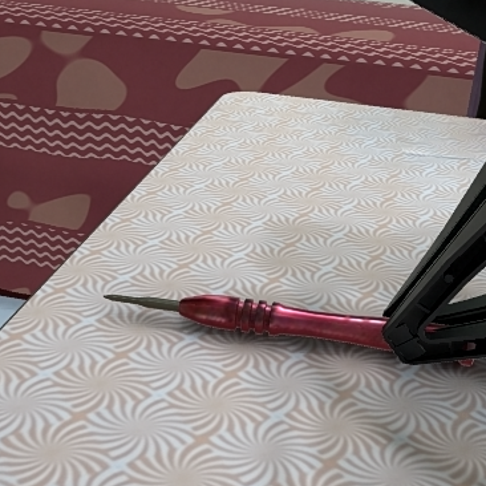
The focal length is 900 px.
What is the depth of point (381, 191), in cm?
42.6
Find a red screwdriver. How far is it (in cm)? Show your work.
Position in the image: (312, 320)
Edges: (103, 296), (380, 332)
Span in the image = √((380 − 103)² + (332 − 296)²) = 279 px
Physical span ≈ 9.1 cm
Depth = focal length × physical span / span in the image = 900 × 9.1 / 279 = 29.4 cm
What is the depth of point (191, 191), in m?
0.410
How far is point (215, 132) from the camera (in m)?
0.496
